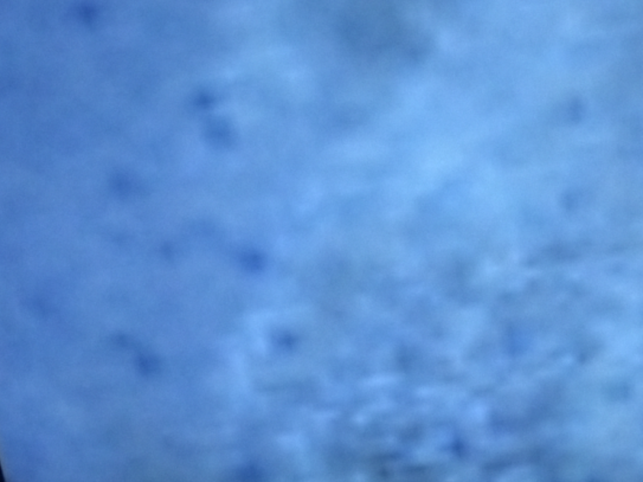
In camera coordinates, the spot at x=590, y=458 has a depth of 7.9 centimetres.
The image puts the spot at x=302, y=95 at a depth of 6.8 centimetres.
Looking through the camera, the spot at x=375, y=262 is about 7.2 centimetres away.
